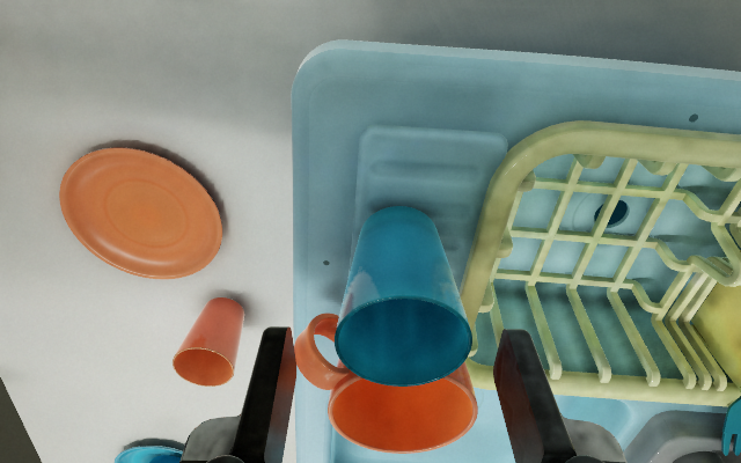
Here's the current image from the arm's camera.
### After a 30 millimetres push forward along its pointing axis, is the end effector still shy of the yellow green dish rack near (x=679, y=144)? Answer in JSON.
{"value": true}

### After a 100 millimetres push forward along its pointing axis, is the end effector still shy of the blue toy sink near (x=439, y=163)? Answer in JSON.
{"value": false}

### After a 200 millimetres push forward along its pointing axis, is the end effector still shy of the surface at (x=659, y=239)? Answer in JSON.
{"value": false}

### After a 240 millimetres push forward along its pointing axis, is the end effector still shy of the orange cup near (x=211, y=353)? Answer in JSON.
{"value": false}

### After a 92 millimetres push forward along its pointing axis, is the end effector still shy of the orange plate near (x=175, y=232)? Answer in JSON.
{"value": true}

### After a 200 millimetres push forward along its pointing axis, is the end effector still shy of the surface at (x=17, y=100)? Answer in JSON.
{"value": false}

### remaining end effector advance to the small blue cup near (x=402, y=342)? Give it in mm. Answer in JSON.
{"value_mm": 13}

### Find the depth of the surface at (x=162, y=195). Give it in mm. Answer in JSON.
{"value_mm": 289}

